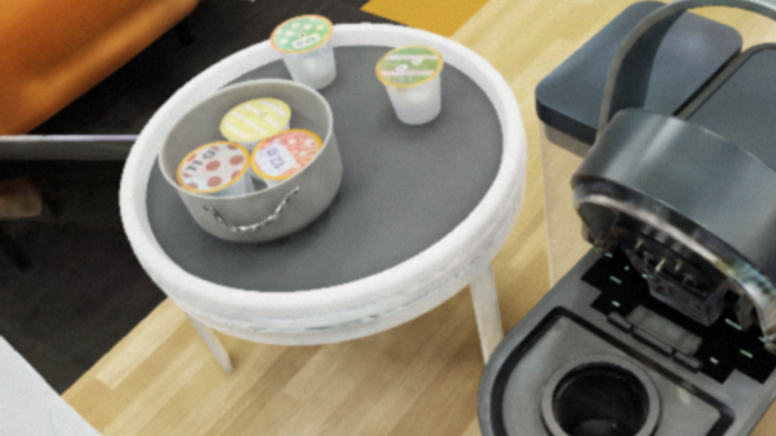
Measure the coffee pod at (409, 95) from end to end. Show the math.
True size ~ 6.0 cm
Endpoints: (409, 44), (409, 124)
Size in the image = 124 - 44 = 80 px
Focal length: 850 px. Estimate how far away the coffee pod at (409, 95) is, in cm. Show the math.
Distance = focal length * true size / size in the image = 850 * 6.0 / 80 = 63.8 cm
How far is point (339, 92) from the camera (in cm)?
68.8
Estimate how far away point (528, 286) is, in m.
0.783
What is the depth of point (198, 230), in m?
0.606
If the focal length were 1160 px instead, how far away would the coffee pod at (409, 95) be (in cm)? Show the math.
Distance = focal length * true size / size in the image = 1160 * 6.0 / 80 = 87.0 cm
